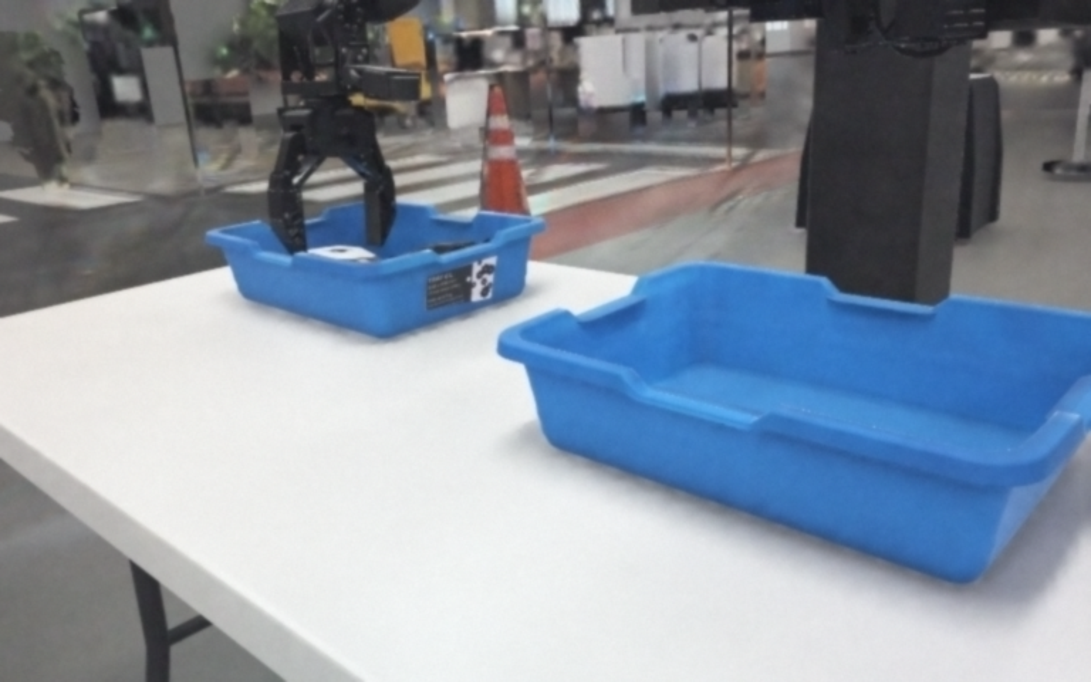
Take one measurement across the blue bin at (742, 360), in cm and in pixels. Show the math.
Real size: about 29.3 cm
Edge pixels: (528, 381), (1073, 454)
Size in the image = sqrt((1073 - 528)^2 + (454 - 381)^2) = 550 px
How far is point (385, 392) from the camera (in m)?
0.701
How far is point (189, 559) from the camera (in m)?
0.486
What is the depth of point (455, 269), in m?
0.852
